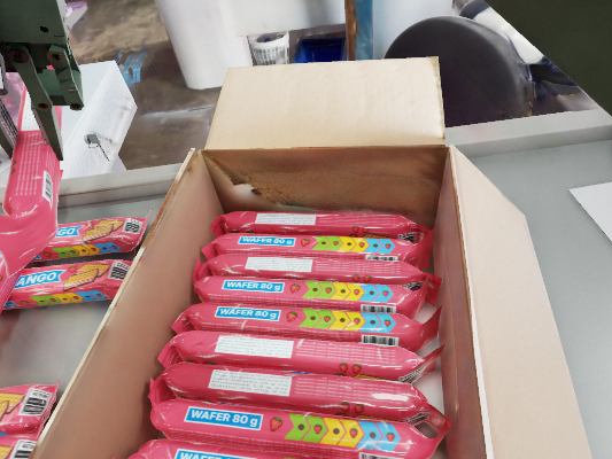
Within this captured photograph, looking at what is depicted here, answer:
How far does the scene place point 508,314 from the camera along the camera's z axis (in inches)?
10.76

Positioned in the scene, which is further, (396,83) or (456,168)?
(396,83)

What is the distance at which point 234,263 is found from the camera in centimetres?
40.1

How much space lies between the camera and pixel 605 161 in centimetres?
49.8

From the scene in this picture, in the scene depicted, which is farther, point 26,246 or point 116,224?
point 116,224

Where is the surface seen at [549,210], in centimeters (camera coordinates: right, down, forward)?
(27.6, -2.2, 45.6)

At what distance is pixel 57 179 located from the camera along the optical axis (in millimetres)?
339

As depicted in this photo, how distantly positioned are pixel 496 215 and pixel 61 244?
471mm

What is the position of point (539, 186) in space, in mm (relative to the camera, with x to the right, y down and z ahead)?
(280, -52, 483)

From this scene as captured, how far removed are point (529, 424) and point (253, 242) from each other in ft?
0.91

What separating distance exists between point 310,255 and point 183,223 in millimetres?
124

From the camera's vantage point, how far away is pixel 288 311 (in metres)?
0.36

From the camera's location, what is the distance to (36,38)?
23.6cm

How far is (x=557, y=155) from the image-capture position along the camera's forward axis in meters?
0.52

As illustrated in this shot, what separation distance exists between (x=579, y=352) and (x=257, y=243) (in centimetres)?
30.7

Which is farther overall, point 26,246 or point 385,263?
point 385,263

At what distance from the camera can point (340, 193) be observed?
0.42 meters

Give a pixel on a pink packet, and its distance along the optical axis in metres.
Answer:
[23,207], 0.281 metres
